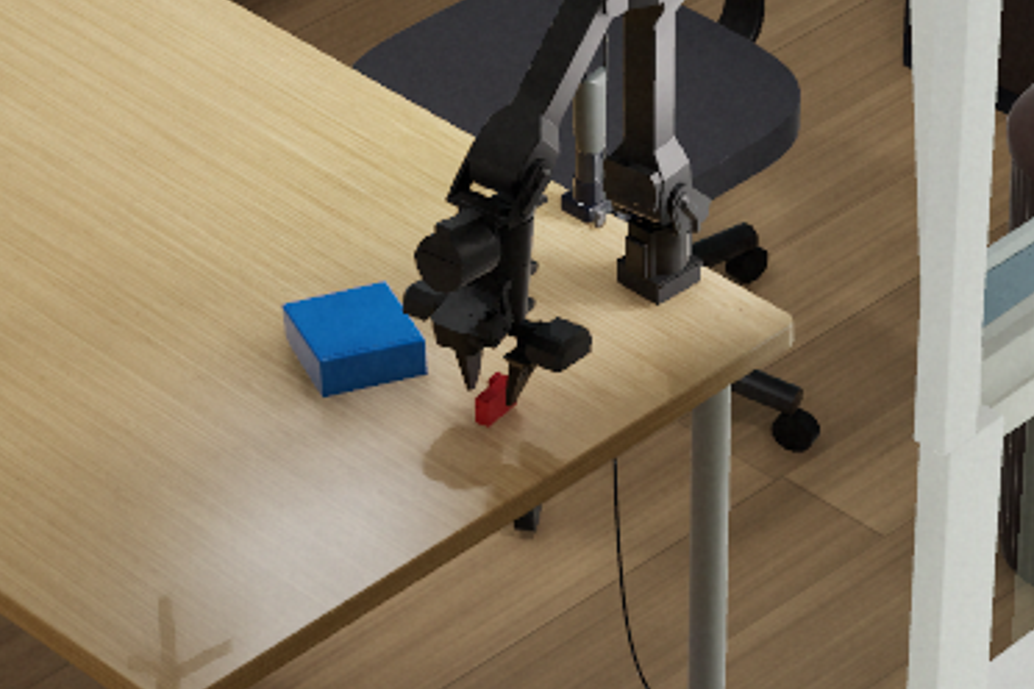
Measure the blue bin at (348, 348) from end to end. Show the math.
Physical span: about 12.3 cm
Endpoints: (295, 352), (416, 325)
Span in pixels = sqrt((416 - 295)^2 + (352 - 325)^2) = 124 px
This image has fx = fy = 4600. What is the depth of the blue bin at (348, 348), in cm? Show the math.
Distance = focal length * physical span / span in pixels = 4600 * 12.3 / 124 = 456.3 cm
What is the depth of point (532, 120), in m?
4.316
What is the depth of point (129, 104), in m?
4.920
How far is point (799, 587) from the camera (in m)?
5.447
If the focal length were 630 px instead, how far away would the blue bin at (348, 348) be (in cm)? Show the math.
Distance = focal length * physical span / span in pixels = 630 * 12.3 / 124 = 62.5 cm
